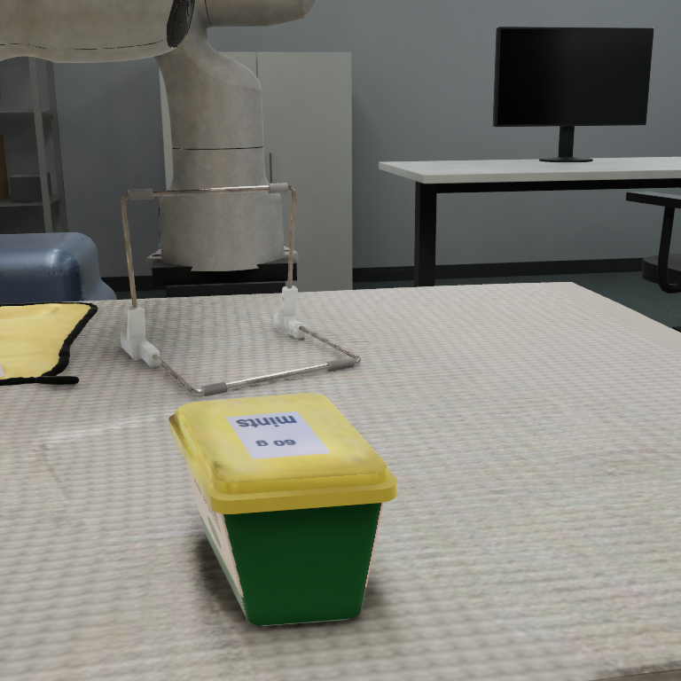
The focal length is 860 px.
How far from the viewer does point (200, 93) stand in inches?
38.16

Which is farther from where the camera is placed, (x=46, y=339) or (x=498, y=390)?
(x=46, y=339)

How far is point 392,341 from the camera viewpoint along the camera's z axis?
2.462ft

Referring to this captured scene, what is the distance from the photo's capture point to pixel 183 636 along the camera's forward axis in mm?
332

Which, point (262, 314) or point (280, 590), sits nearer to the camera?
point (280, 590)

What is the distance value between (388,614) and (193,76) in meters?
0.76

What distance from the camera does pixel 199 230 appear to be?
100.6 centimetres

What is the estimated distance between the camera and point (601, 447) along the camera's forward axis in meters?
0.51

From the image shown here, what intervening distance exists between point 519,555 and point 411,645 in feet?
0.28

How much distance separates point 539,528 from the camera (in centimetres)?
41.5

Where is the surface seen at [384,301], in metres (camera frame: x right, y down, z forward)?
(0.047, -0.042, 0.910)

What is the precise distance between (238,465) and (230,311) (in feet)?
1.82

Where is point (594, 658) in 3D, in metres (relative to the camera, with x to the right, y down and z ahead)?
(0.094, 0.117, 0.317)

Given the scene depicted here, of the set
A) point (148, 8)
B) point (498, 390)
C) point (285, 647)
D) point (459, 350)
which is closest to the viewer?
point (285, 647)

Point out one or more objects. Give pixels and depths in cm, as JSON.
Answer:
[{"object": "wire rack", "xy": [288, 321], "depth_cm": 76.9}, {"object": "yellow towel", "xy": [34, 348], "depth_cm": 73.3}]

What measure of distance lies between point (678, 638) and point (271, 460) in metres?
0.17

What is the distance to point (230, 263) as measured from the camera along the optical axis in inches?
39.65

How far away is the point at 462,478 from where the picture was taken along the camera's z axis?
1.548 feet
